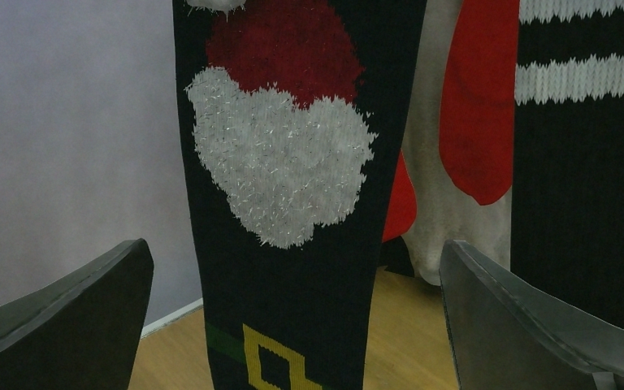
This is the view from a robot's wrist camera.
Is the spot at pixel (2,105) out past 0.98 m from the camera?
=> Nope.
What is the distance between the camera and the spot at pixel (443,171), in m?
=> Approx. 0.503 m.
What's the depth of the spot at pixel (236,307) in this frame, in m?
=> Approx. 0.211 m.
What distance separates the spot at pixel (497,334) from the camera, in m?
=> Approx. 0.105 m.
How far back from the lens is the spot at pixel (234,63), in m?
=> Approx. 0.155 m.
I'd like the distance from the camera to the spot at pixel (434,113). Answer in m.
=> Approx. 0.480 m.
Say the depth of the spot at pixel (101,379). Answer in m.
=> Approx. 0.121 m.
